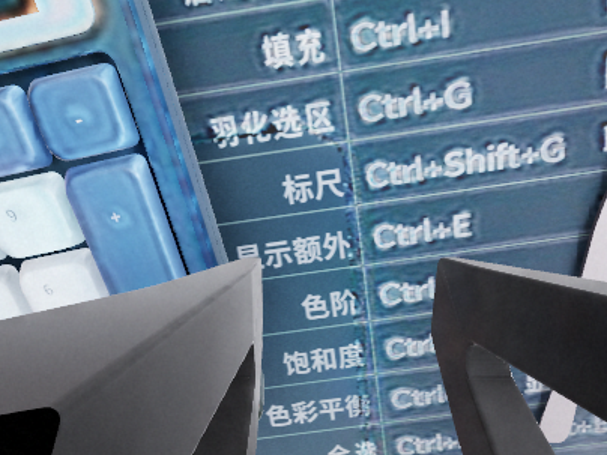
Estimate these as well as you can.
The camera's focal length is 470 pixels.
- Euclidean distance the spot at (36, 69) to the spot at (418, 207) (cm): 9.6
- the spot at (102, 209) distance from lens (cm): 9.8
- distance from camera to the spot at (232, 232) (cm): 12.9
- the spot at (164, 3) depth from viewpoint (cm): 10.8
- the spot at (580, 263) vs the spot at (36, 69) depth delta (cm): 4.3
- the spot at (472, 93) → the spot at (580, 263) length (cm): 5.8
- the spot at (472, 93) depth (from camera) (cm): 11.8
